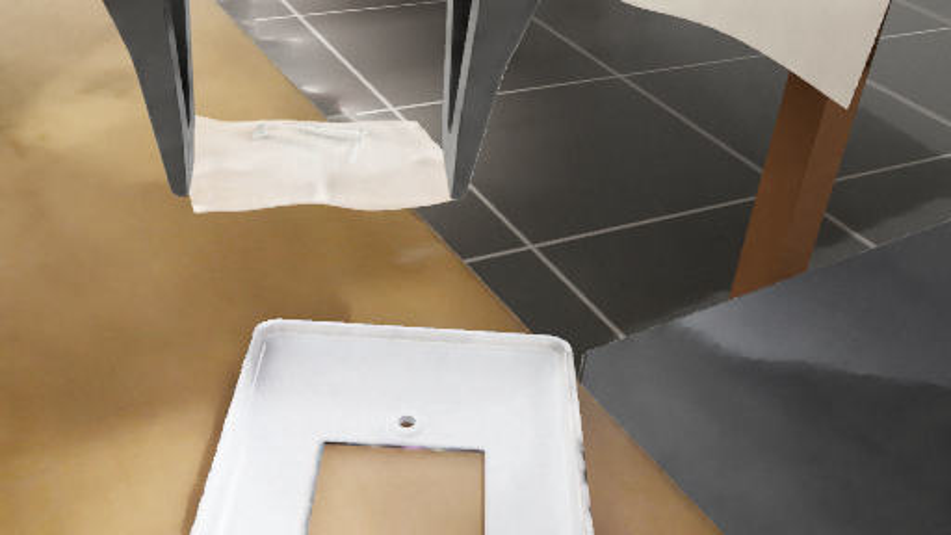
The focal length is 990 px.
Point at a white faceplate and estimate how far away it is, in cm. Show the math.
Position in the image: (301, 366)
Edge pixels: (222, 427), (581, 427)
Span in pixels = 581 − 222 = 359 px
True span ≈ 8.0 cm
Distance from the camera = focal length × true span ÷ span in pixels = 990 × 8.0 ÷ 359 = 22.1 cm
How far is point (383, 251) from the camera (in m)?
0.29
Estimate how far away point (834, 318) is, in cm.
63.8
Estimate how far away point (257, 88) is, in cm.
37.6
